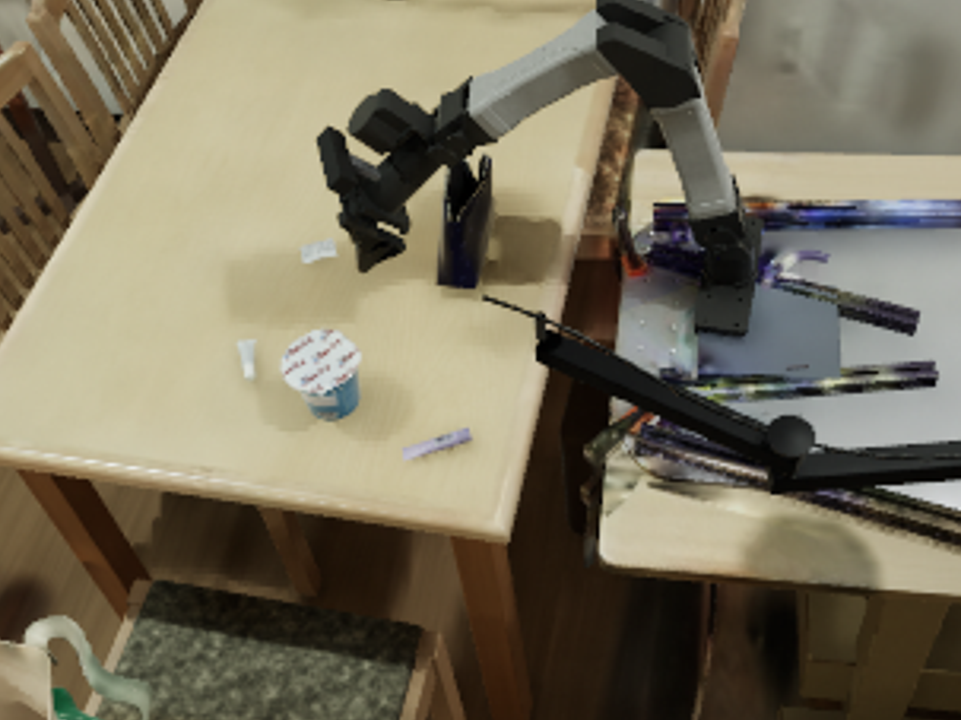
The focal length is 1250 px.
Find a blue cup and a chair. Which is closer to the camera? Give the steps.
Blue cup: pixel (325, 360), depth ≈ 156.1 cm
Chair: pixel (87, 96), depth ≈ 218.2 cm
Comparison: 156.1 < 218.2
Answer: blue cup
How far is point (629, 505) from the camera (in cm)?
149.3
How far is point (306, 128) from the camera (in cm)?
197.3
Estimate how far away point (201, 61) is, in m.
2.11
